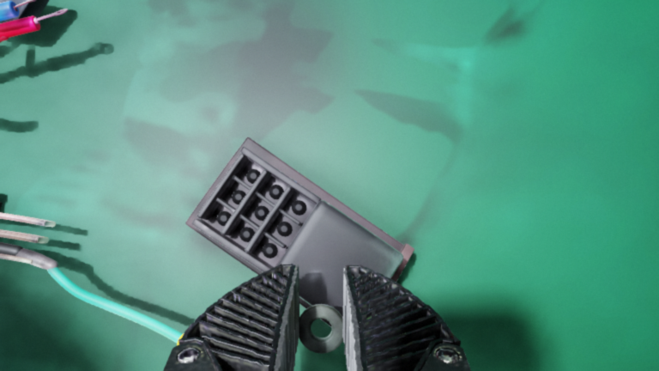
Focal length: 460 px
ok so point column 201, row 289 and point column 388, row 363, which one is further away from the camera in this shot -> point column 201, row 289
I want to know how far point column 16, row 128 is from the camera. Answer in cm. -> approx. 24.5 cm
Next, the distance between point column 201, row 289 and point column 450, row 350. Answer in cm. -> approx. 15.5 cm
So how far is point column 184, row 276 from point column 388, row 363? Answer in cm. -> approx. 15.5 cm
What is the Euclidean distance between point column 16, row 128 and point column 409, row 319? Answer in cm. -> approx. 23.2 cm
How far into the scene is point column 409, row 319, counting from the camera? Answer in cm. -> approx. 12.6 cm
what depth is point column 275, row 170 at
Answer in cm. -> approx. 19.4 cm
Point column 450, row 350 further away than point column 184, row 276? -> no
